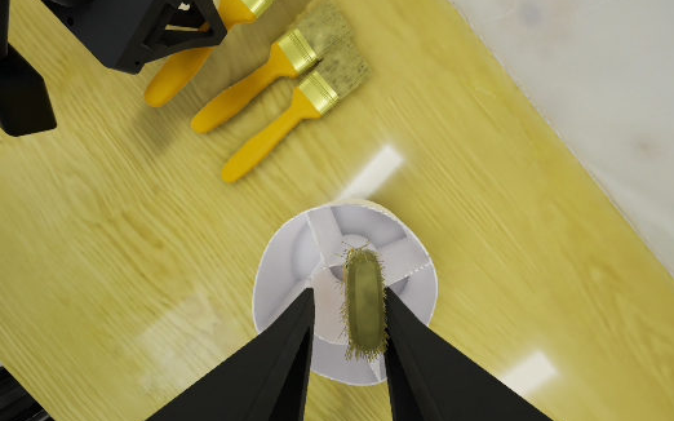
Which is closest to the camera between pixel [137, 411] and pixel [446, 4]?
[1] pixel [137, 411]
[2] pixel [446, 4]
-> [2]
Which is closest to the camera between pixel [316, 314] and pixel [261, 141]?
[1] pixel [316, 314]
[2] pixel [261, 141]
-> [1]
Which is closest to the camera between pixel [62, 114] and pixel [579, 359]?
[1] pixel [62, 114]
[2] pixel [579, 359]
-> [2]
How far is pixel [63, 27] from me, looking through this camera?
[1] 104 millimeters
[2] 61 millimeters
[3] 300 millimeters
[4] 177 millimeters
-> [3]
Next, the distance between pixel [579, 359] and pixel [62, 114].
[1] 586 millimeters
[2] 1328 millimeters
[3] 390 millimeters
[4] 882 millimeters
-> [1]
